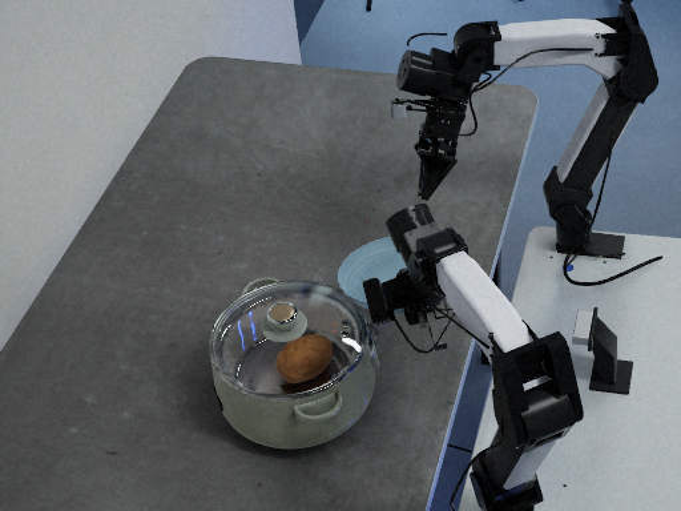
Before I do anything, I need to know how wide the clear lid seen at (x=275, y=353) is. No need to be exact. Tell me briefly. -> Something like 0.2 m.
Tell me how far into the scene the clear lid seen at (x=275, y=353) sits, measured from the camera. No need to be exact. Tell me briefly. -> Looks like 1.7 m.
